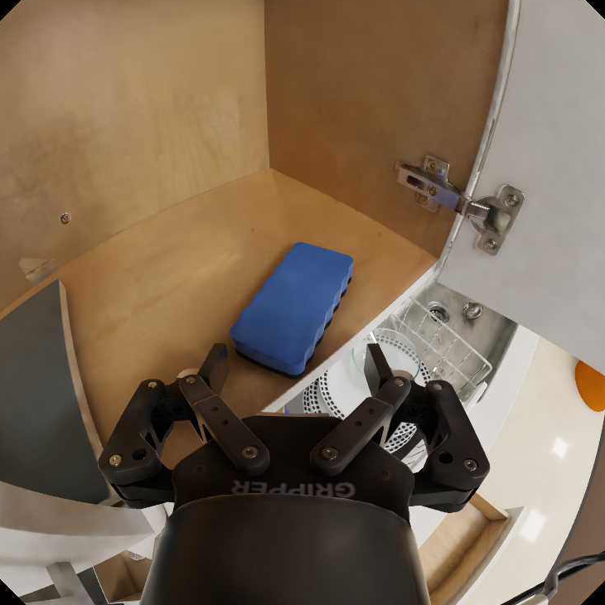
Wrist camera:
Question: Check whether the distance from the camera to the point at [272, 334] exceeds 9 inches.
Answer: No

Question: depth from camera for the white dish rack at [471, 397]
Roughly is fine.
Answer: Approx. 21 inches

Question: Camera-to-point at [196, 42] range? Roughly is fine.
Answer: Approx. 8 inches

